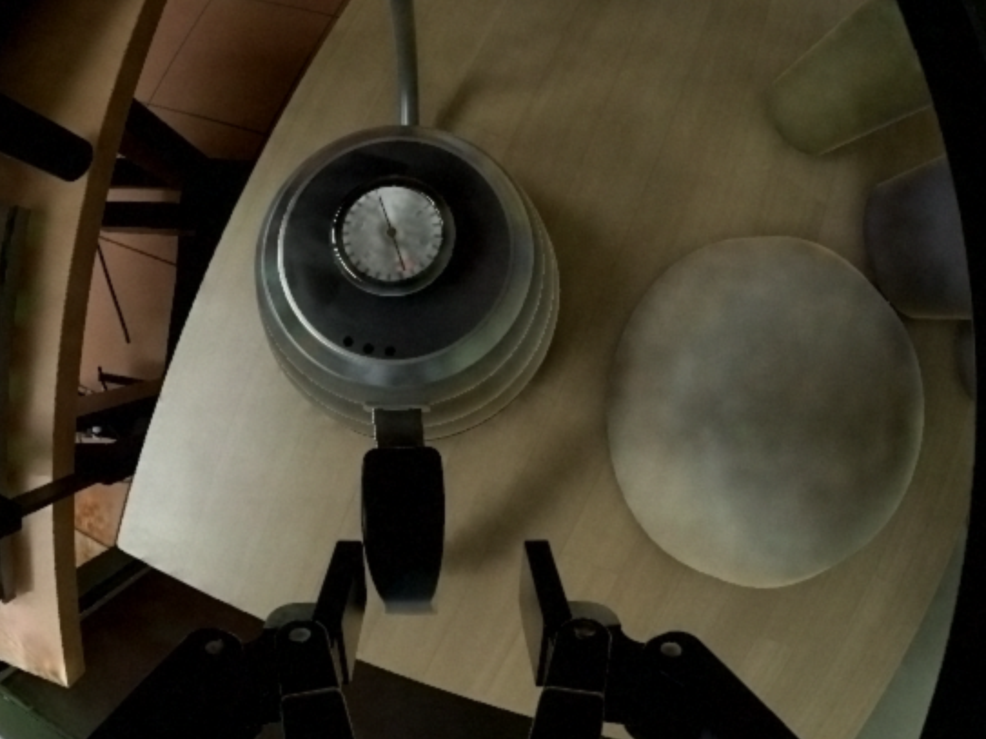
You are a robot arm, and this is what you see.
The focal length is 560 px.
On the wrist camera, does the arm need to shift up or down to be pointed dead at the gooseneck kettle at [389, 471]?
Up.
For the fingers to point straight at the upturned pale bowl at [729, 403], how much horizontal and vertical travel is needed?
Right: 4.6 inches, up: 1.2 inches.
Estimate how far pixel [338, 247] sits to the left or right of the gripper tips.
Left: 1.1 inches.
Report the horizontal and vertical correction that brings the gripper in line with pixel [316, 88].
Left: 2.6 inches, up: 6.8 inches.
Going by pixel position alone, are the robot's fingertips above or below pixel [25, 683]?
Above.
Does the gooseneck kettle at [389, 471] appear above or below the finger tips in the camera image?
Above.
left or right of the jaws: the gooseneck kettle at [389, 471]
Left.
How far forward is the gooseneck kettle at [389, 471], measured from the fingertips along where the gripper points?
0.6 inches.
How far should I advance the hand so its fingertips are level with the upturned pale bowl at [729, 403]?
2.5 inches.
